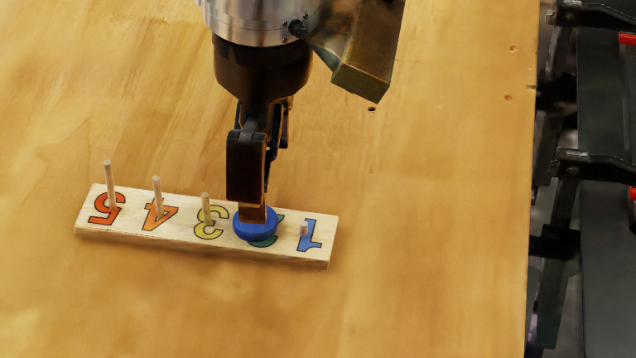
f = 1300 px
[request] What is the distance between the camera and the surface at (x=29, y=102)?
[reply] around 121.8 cm
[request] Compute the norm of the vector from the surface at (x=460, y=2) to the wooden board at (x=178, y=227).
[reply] around 43.7 cm
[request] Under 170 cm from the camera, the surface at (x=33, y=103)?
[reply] yes
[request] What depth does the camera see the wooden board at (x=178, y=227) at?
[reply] around 108.2 cm
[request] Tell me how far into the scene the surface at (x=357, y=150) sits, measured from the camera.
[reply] around 117.6 cm
